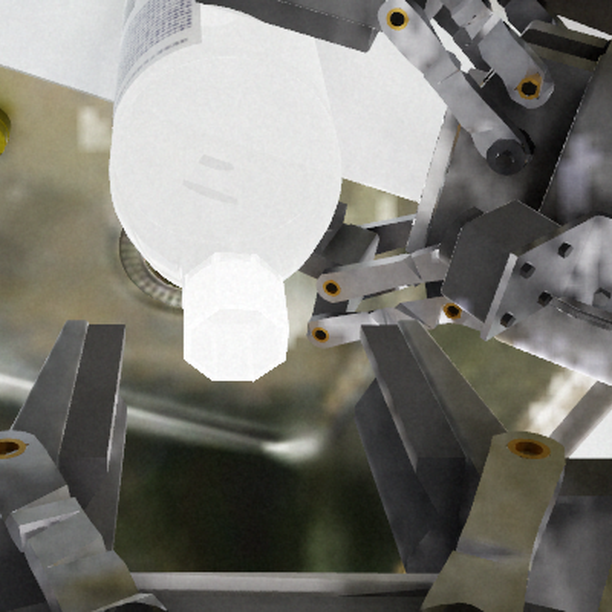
How far forward until the jaws are level with the translucent white bottle at 228,204?
1. 78 mm 2. 230 mm 3. 45 mm 4. 134 mm
3. 45 mm
alignment move for the translucent white bottle at 228,204?
1. left 1 mm / up 23 mm 2. left 1 mm / down 23 mm
1. left 1 mm / up 23 mm
What's the left-right and up-down distance between where the gripper is pointing and the surface at 459,265?
1. left 59 mm / up 5 mm 2. right 59 mm / up 5 mm
2. right 59 mm / up 5 mm
